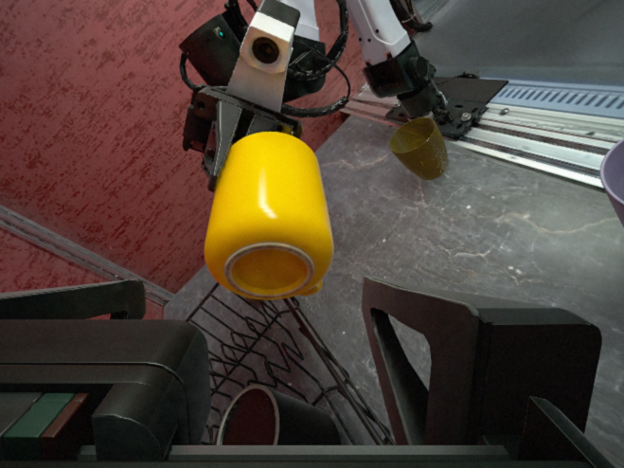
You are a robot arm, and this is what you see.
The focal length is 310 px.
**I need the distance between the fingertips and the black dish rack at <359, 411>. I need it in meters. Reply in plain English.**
I'd put it at 0.176 metres.

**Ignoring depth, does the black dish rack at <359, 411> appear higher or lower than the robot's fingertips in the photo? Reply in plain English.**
The black dish rack at <359, 411> is lower in the photo.

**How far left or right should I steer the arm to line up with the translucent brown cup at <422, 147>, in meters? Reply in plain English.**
Around 0.199 metres to the right.

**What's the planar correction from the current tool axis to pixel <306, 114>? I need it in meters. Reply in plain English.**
Shift 0.031 metres to the right and 0.093 metres up.

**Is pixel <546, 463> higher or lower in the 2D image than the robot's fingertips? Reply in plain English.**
Pixel <546, 463> is lower in the 2D image.

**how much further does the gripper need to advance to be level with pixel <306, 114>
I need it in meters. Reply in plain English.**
Estimated 0.239 metres.

